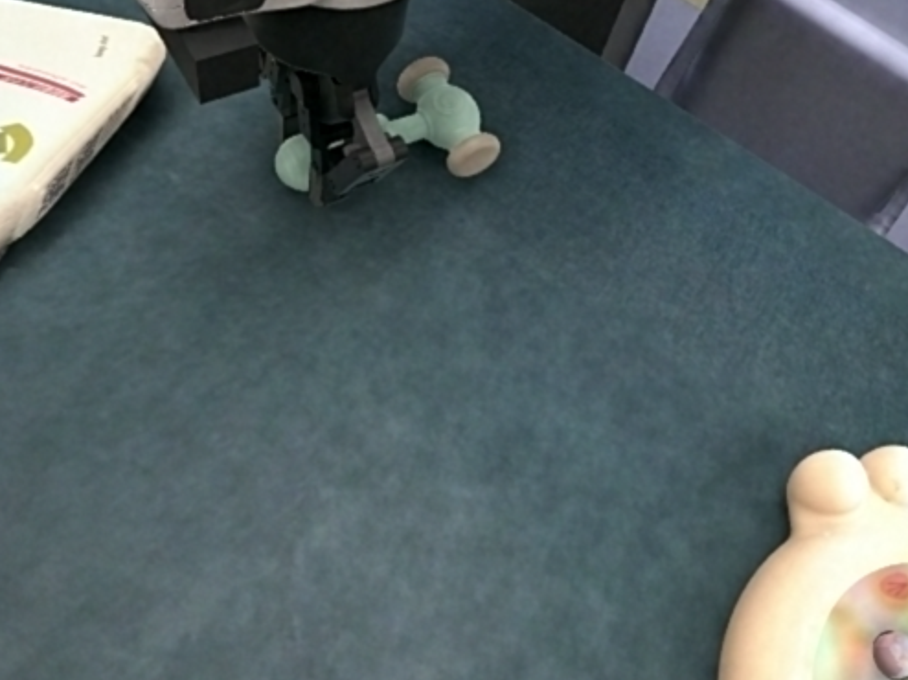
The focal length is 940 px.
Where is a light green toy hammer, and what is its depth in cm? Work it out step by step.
Position in the image: (473, 147)
Edges: (397, 85), (499, 149)
Apparent span = √((499 − 397)² + (149 − 85)²) = 120 px
True span ≈ 7.5 cm
Depth = focal length × true span ÷ apparent span = 940 × 7.5 ÷ 120 = 58.8 cm
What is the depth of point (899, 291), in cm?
63.3
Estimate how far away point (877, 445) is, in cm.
57.0
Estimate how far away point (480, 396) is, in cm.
51.7
